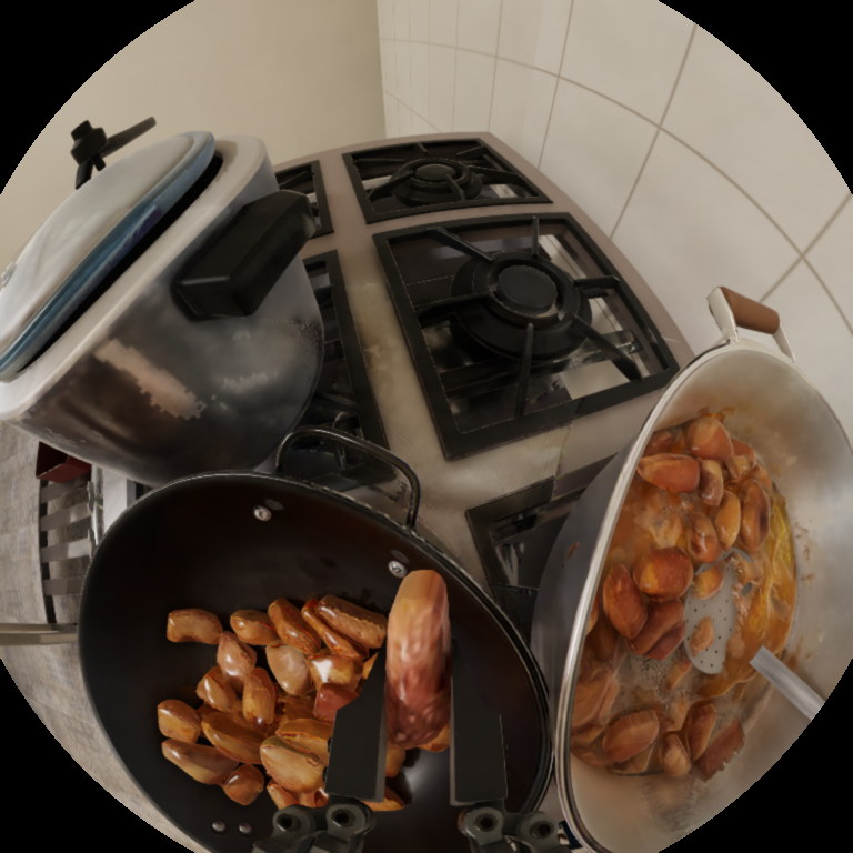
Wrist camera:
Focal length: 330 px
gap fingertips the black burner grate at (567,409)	10.0 inches
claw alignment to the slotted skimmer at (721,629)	right by 10.0 inches, down by 4.5 inches
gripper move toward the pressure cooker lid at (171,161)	left by 5.3 inches, up by 7.9 inches, forward by 3.1 inches
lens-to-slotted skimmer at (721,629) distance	6.6 inches
